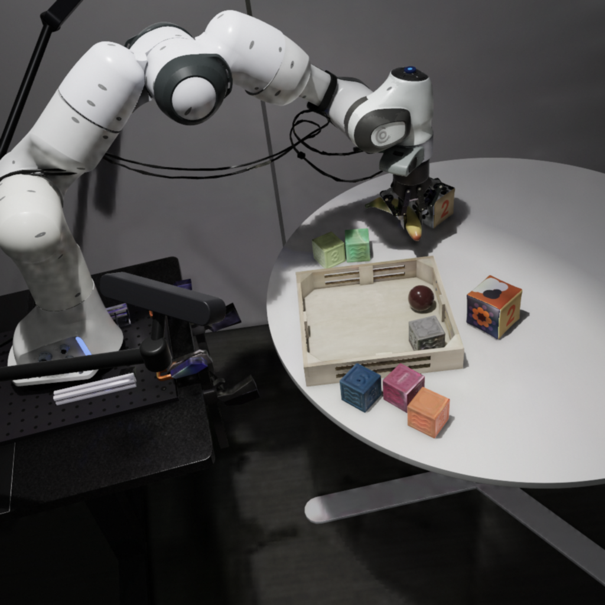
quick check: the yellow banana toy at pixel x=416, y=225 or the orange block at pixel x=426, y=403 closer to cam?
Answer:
The orange block, it seems.
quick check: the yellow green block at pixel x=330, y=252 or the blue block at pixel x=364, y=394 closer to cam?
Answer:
The blue block, it seems.
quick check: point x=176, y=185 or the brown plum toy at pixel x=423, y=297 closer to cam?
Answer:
The brown plum toy at pixel x=423, y=297, it seems.
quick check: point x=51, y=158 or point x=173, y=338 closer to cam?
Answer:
Point x=51, y=158, it seems.
